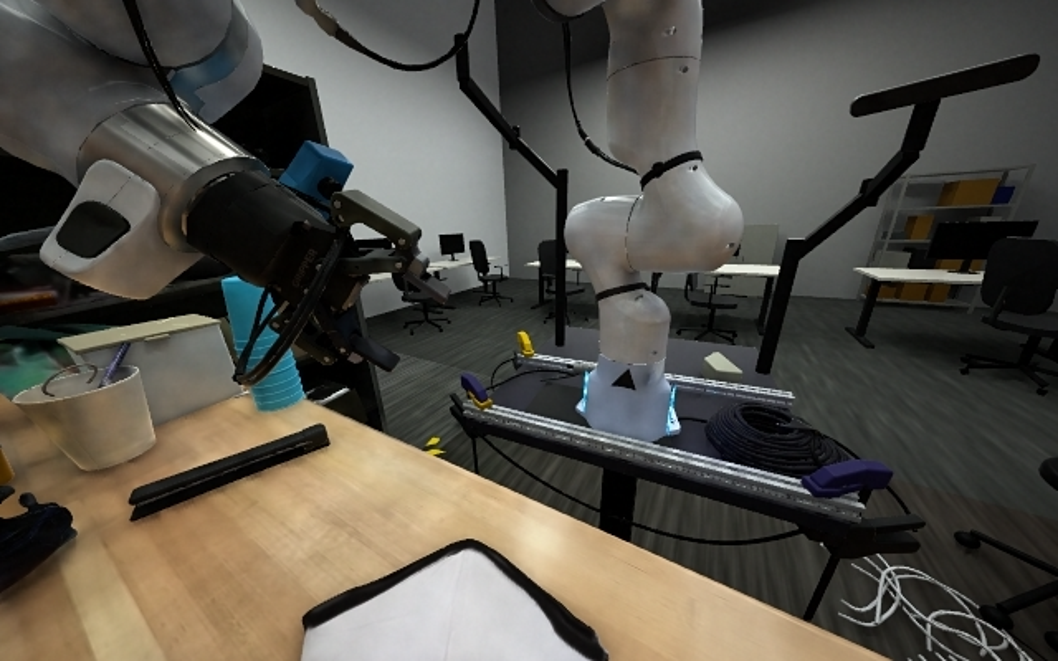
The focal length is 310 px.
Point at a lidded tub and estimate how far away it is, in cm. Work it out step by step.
Location: (172, 367)
Edge pixels: (138, 324), (172, 419)
Size in pixels = √((172 - 138)² + (419 - 324)²) = 101 px
Real size ≈ 17.3 cm
Depth = focal length · real size / size in pixels = 310 · 17.3 / 101 = 53.1 cm
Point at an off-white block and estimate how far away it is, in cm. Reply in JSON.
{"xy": [726, 369], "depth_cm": 69.0}
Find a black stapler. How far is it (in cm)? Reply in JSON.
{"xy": [185, 481], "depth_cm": 38.0}
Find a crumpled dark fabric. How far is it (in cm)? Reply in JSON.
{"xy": [53, 526], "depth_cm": 31.0}
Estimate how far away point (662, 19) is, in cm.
33.6
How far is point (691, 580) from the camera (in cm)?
28.8
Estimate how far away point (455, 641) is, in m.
0.241
